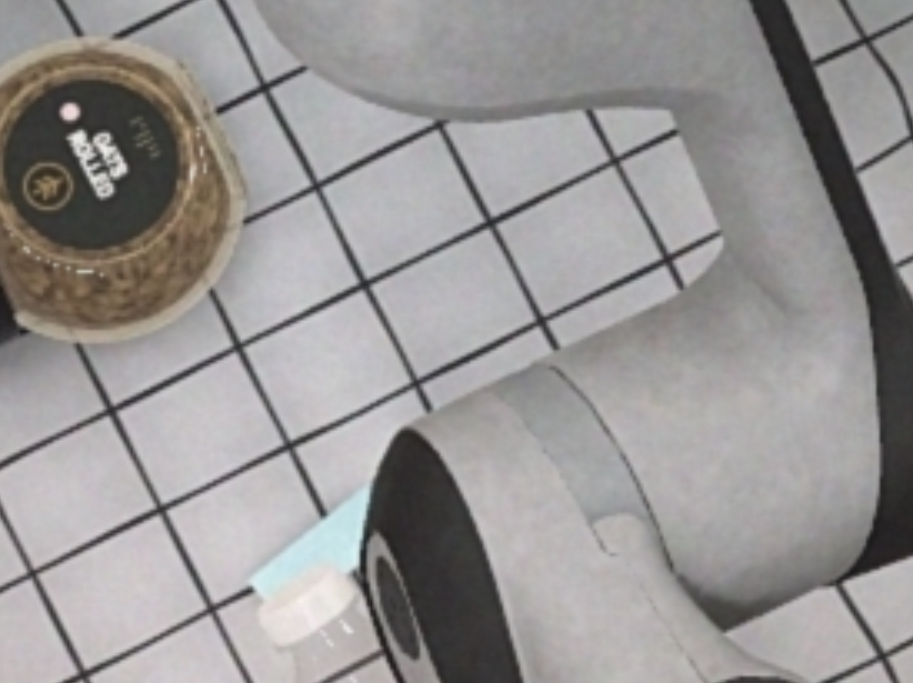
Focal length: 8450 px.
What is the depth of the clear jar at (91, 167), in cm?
280.7
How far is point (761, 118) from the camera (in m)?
2.377
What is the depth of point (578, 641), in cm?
240.7
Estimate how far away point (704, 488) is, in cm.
243.0
